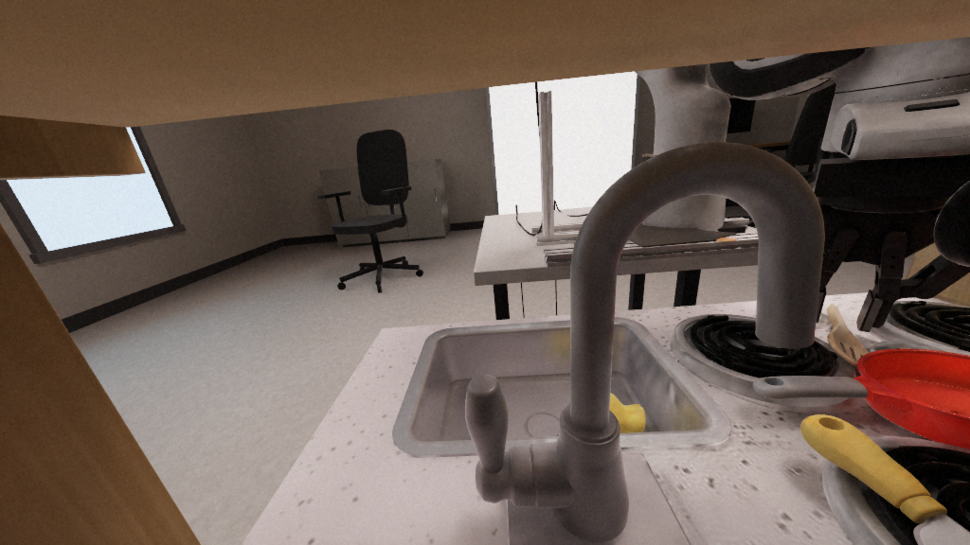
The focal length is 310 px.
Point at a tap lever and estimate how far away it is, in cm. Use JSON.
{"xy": [492, 401], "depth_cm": 14.5}
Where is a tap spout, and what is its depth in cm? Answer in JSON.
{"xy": [786, 249], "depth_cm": 11.7}
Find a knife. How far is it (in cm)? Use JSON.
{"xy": [870, 460], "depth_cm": 16.5}
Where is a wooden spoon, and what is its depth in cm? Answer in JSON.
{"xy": [836, 340], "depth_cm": 27.7}
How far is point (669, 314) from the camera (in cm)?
39.1
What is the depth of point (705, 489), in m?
0.191
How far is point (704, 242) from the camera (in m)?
0.473
